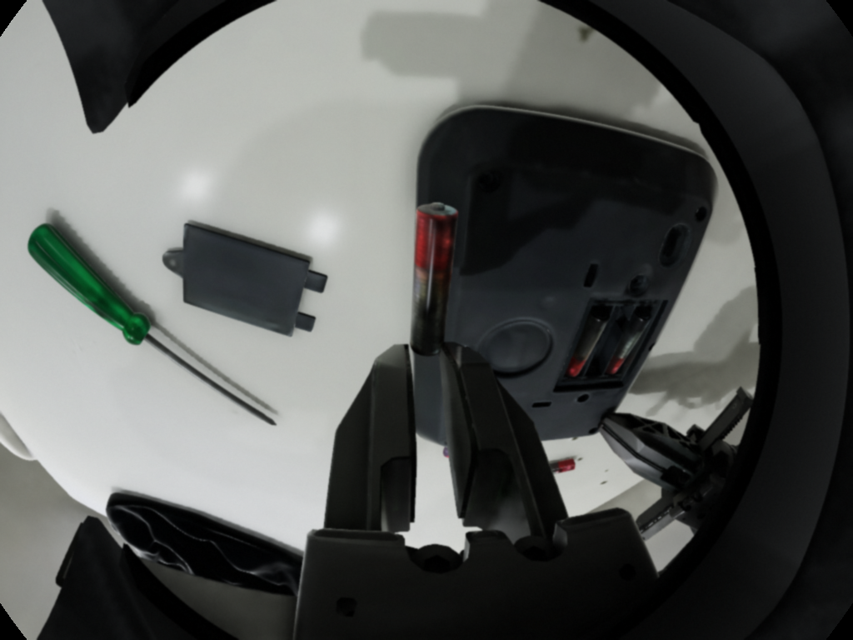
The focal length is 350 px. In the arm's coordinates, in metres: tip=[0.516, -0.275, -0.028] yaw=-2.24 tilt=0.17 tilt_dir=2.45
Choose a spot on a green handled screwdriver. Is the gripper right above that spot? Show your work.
Green handled screwdriver: pixel (101, 299)
Where the gripper would land: (421, 286)
Offset right in the image ~ -0.170 m
Offset up in the image ~ -0.008 m
Image right, in the arm's axes = (cos(yaw), sin(yaw)) = (cos(-2.24), sin(-2.24)) = (-0.620, -0.784)
Image up, in the arm's axes = (-sin(yaw), cos(yaw)) = (0.784, -0.620)
Move = offset right * image right + offset up * image up = -0.170 * (-0.620, -0.784) + (-0.008) * (0.784, -0.620) = (0.099, 0.138) m
New position = tip + move = (0.516, -0.275) + (0.099, 0.138) = (0.615, -0.137) m
Distance to move = sqrt(0.099**2 + 0.138**2) = 0.170 m
Lined up (within 0.02 m)? 0.170 >= 0.02, so no
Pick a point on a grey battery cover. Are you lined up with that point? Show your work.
Grey battery cover: pixel (231, 270)
Where the gripper would land: (421, 286)
Offset right in the image ~ -0.085 m
Offset up in the image ~ 0.001 m
Image right, in the arm's axes = (cos(yaw), sin(yaw)) = (cos(-2.24), sin(-2.24)) = (-0.620, -0.784)
Image up, in the arm's axes = (-sin(yaw), cos(yaw)) = (0.784, -0.620)
Move = offset right * image right + offset up * image up = -0.085 * (-0.620, -0.784) + 0.001 * (0.784, -0.620) = (0.053, 0.066) m
New position = tip + move = (0.516, -0.275) + (0.053, 0.066) = (0.569, -0.209) m
Distance to move = sqrt(0.053**2 + 0.066**2) = 0.085 m
Lined up (within 0.02 m)? 0.085 >= 0.02, so no
